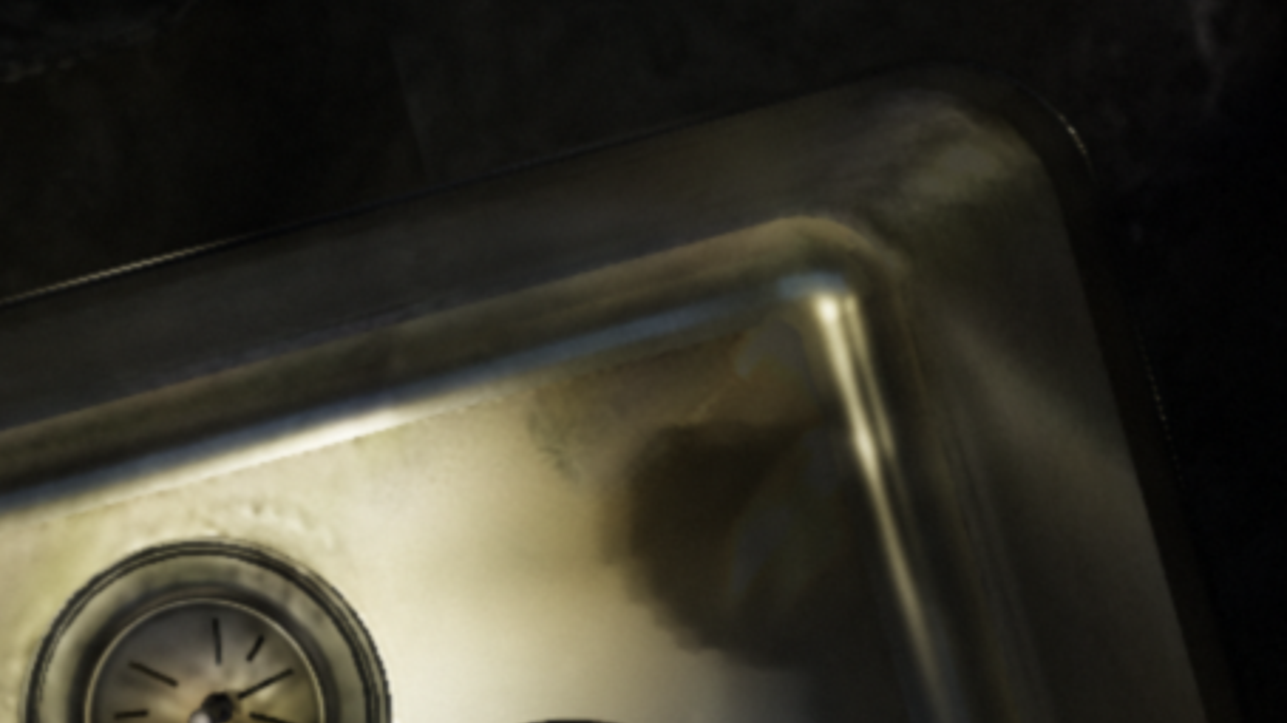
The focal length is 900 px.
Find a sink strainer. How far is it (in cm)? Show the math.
Position in the image: (214, 704)
Edges: (82, 720), (328, 720)
Apparent span = 328 - 82 = 246 px
True span ≈ 8.3 cm
Distance from the camera = focal length * true span / apparent span = 900 * 8.3 / 246 = 30.4 cm
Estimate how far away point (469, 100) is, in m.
0.158
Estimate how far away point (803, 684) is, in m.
0.306
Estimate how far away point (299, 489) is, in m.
0.305
